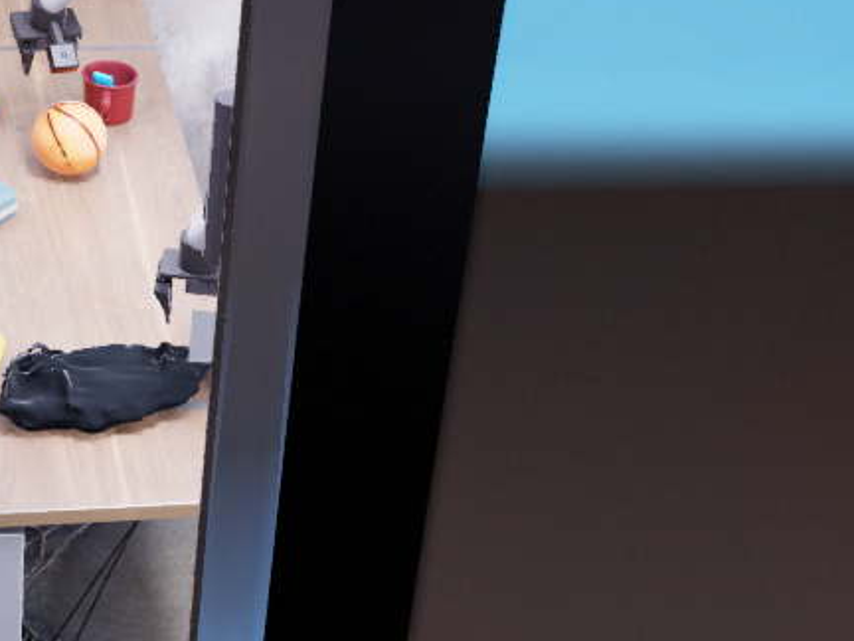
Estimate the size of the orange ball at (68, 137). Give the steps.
True size ≈ 11.6 cm
Edges: (31, 137), (106, 137)
Size in the image = 106 - 31 = 75 px
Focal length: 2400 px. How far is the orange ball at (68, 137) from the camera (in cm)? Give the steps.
Depth = focal length · true size / size in the image = 2400 · 11.6 / 75 = 371.2 cm
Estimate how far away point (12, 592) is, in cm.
326.4
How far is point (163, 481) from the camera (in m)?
3.258
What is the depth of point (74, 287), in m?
3.597
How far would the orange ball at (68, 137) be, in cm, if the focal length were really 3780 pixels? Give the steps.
Depth = focal length · true size / size in the image = 3780 · 11.6 / 75 = 584.6 cm
